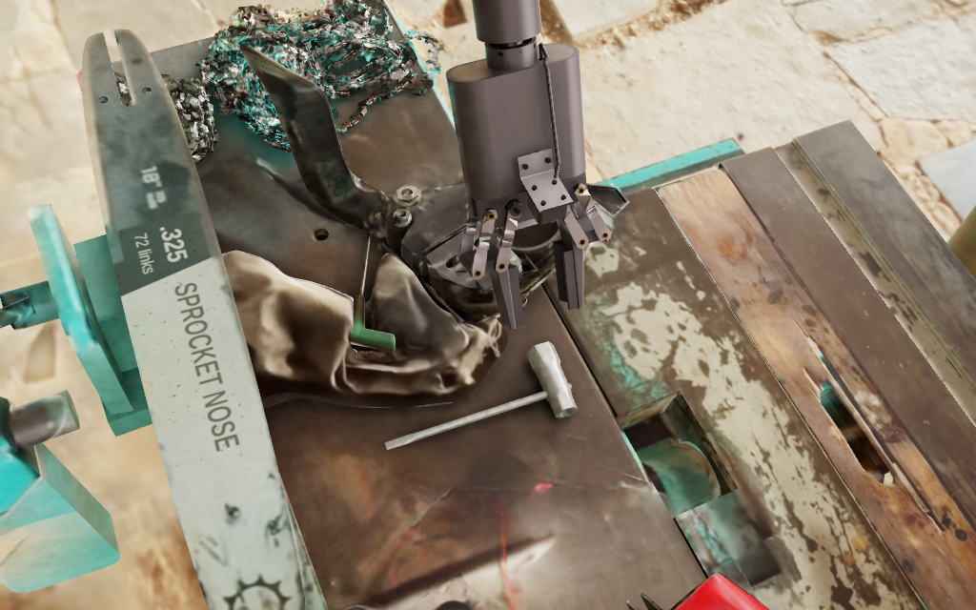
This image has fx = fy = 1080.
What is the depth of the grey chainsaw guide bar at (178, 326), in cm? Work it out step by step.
True span ≈ 7.5 cm
Opposite edges: (131, 339), (238, 311)
Span in pixels = sqrt((238 - 131)^2 + (339 - 311)^2) = 111 px
Depth = focal length * true span / span in pixels = 1080 * 7.5 / 111 = 73.0 cm
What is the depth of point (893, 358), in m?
0.946
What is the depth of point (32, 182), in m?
2.080
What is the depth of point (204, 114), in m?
1.034
